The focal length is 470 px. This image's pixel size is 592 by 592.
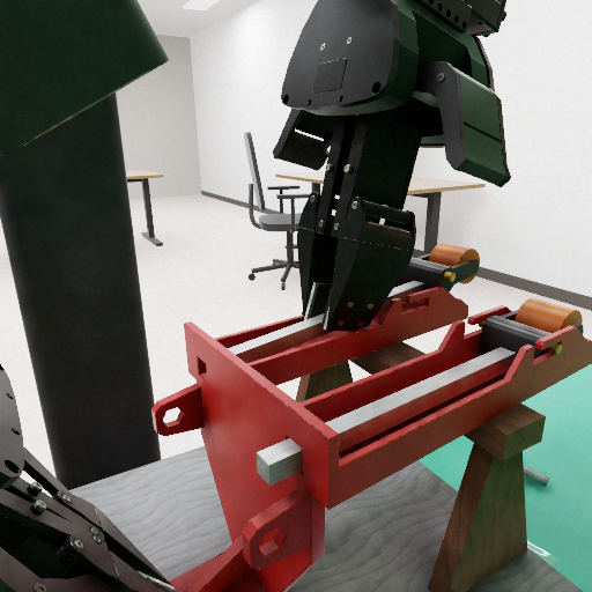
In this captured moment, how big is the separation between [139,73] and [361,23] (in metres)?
0.120

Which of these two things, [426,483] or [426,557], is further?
[426,483]

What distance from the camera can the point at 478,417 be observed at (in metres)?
0.179

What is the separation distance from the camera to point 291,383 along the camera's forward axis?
2190 mm

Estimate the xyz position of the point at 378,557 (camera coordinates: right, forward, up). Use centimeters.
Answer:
(3.9, 22.4, -12.4)

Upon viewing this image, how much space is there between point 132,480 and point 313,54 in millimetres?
250

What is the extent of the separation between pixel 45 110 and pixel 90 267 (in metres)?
0.602

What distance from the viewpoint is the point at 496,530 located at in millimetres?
205

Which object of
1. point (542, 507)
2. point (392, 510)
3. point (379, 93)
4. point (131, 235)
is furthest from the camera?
point (131, 235)

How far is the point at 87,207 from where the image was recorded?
0.634 m

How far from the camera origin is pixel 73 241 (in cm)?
63.7

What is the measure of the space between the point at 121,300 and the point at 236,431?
553 millimetres

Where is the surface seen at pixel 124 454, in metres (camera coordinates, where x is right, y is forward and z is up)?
(-0.277, 0.761, -0.256)

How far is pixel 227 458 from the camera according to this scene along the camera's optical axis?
0.673ft

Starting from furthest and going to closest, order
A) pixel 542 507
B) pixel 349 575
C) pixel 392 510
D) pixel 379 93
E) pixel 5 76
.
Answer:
pixel 542 507 → pixel 392 510 → pixel 349 575 → pixel 379 93 → pixel 5 76

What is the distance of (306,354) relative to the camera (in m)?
0.218

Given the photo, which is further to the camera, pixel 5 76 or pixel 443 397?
pixel 443 397

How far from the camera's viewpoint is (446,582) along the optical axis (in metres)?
0.200

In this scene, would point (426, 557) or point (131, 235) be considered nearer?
point (426, 557)

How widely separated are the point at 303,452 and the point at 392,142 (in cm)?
14.9

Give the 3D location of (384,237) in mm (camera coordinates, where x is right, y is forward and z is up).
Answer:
(41, 220, 27)

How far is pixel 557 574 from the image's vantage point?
0.703 feet

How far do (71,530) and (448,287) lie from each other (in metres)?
0.216
